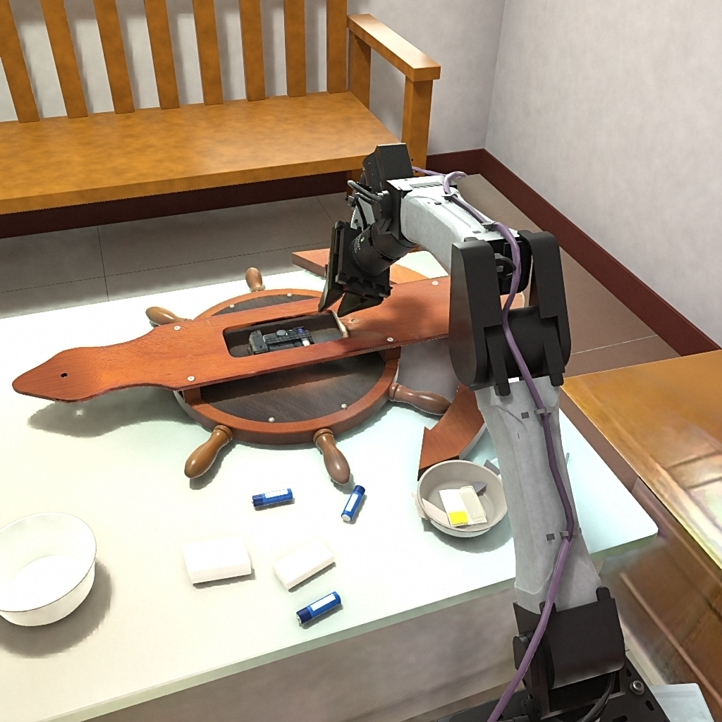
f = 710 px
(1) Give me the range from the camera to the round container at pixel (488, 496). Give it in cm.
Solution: 88.8 cm
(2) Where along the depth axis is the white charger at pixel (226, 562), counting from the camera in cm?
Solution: 78.3 cm
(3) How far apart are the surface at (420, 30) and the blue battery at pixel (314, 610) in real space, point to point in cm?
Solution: 225.5 cm
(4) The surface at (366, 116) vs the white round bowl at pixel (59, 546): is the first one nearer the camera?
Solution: No
